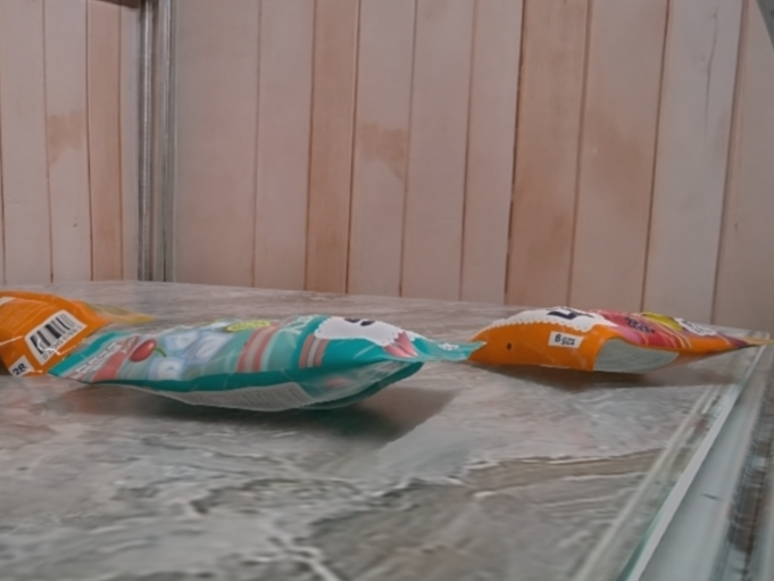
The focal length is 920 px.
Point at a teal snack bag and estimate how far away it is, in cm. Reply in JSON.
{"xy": [376, 355], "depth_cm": 32.9}
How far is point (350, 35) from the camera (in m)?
1.047
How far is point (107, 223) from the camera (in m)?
1.118
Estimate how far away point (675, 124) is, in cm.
89.2
